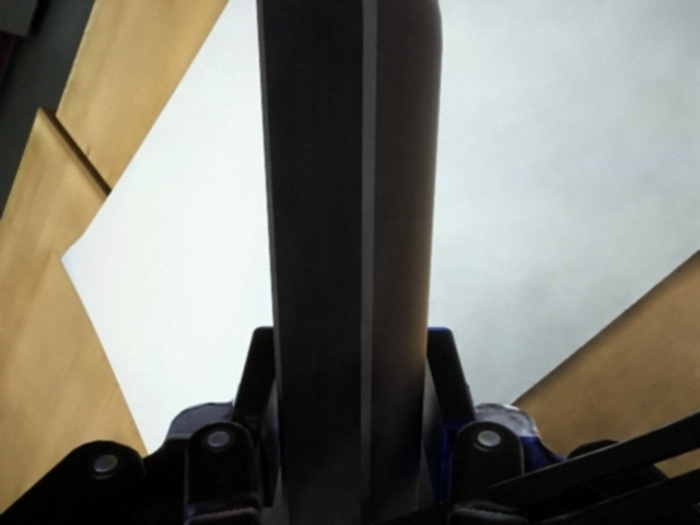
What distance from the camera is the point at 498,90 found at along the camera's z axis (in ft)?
1.06

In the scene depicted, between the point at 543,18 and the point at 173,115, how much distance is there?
0.27m

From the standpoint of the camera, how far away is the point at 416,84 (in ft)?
0.36

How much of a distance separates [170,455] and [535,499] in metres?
0.07

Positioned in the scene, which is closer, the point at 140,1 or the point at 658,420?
the point at 658,420

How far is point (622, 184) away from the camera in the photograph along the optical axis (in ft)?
0.94

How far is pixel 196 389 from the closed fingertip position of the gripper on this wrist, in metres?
0.32

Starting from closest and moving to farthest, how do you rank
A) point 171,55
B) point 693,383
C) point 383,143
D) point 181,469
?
1. point 383,143
2. point 181,469
3. point 693,383
4. point 171,55

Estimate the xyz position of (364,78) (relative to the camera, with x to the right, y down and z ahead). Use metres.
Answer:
(0.002, -0.026, 0.101)

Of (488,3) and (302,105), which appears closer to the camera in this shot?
(302,105)

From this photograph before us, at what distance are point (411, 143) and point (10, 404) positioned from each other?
63.9 centimetres

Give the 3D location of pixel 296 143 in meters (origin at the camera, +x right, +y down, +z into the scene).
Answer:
(-0.009, -0.021, 0.124)

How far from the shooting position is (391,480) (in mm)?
138

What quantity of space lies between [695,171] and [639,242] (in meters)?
0.03

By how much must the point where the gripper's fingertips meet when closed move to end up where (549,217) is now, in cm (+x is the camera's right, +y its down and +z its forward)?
(8.5, -4.3, 13.5)

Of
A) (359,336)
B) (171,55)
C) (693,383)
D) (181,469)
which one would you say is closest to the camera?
(181,469)

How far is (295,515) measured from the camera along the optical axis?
0.16 meters

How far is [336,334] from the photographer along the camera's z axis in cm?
14.7

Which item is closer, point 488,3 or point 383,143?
point 383,143

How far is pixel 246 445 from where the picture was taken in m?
0.12

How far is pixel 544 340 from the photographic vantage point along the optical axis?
30.9cm

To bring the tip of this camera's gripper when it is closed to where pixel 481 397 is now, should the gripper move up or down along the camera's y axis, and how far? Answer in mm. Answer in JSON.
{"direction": "down", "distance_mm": 39}

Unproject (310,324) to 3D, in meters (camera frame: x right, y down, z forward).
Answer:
(-0.008, 0.012, 0.141)

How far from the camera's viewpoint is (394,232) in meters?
0.12

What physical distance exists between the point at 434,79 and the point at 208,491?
75mm

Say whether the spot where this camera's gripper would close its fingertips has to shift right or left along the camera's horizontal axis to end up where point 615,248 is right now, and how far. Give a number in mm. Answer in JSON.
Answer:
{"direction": "right", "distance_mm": 107}

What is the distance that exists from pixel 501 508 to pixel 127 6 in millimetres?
505
